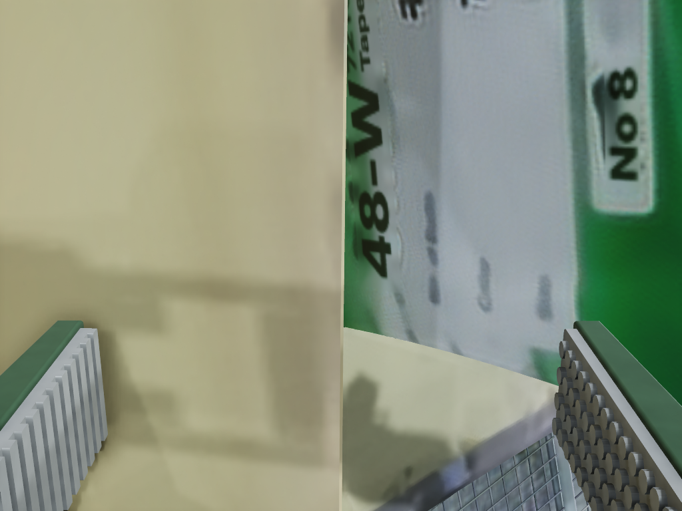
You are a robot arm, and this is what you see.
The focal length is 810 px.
Between pixel (531, 150) and the metal wire cage cart located at (549, 440), the one closer to the camera is pixel (531, 150).
The picture puts pixel (200, 35) at a depth of 14.0 centimetres.
The camera depth at pixel (523, 112) is 32.6 centimetres.
Pixel (66, 105) lies at roughly 14.6 centimetres from the camera.
Pixel (591, 291) sits 31.6 centimetres from the camera.
Going straight from the metal wire cage cart located at (549, 440) to pixel (591, 291) covers 180.3 centimetres.
The z-distance from the camera to pixel (75, 415) is 13.3 centimetres.
The camera is separated from pixel (43, 231) by 15.1 centimetres.
